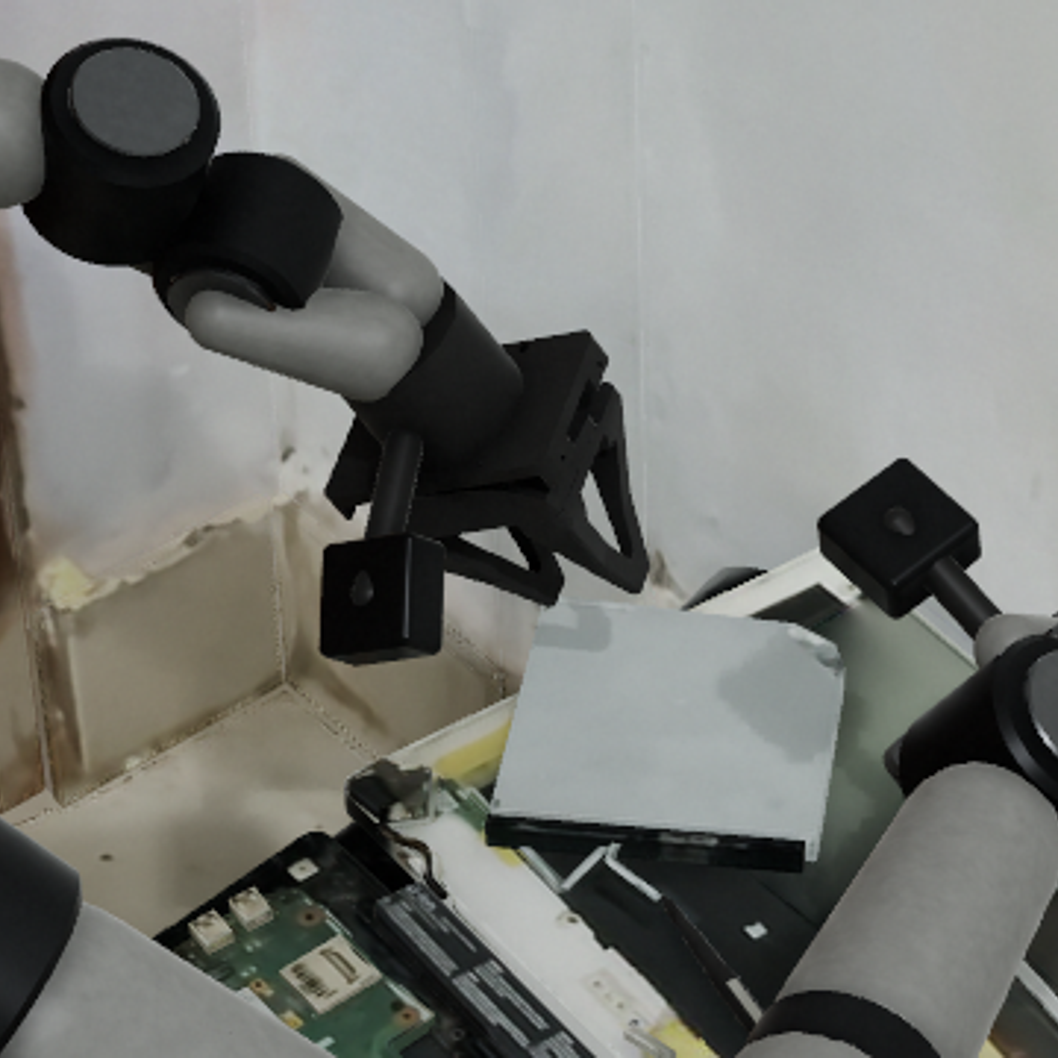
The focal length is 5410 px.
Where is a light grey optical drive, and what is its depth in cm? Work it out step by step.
Location: (715, 783)
Endpoints: (514, 719), (834, 758)
Size in pixels = √((834 − 514)² + (758 − 719)²) = 322 px
True size ≈ 12.4 cm
Distance from the camera = focal length × true size / size in pixels = 5410 × 12.4 / 322 = 208.3 cm
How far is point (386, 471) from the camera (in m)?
1.938
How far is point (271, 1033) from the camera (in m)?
1.431
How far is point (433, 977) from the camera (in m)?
1.993
